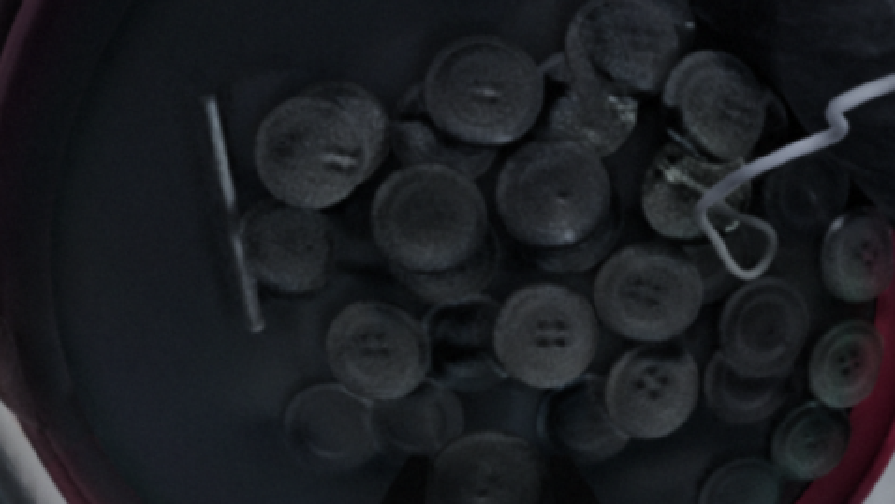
The horizontal offset in the image from the tool tip to the small pin at 253,310 is 2.1 inches to the left.
The small pin at 253,310 has a depth from the camera of 6.1 inches.
